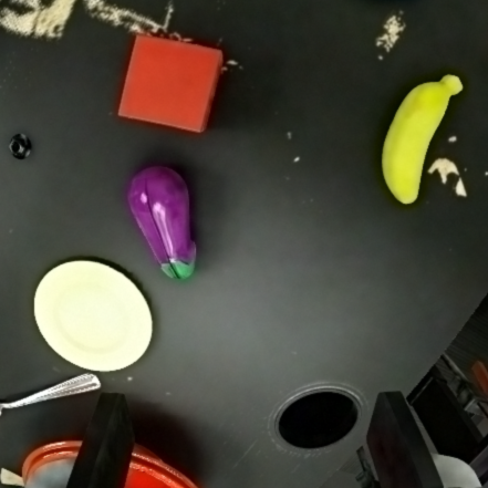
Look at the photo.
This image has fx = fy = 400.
Measure the width of the purple eggplant toy at [173, 248] from the image.
A) 5.3 centimeters
B) 3.0 centimeters
B) 3.0 centimeters
For this photo, is the red block or the yellow banana toy at [416, 134] closer to the camera?
A) the red block
B) the yellow banana toy
A) the red block
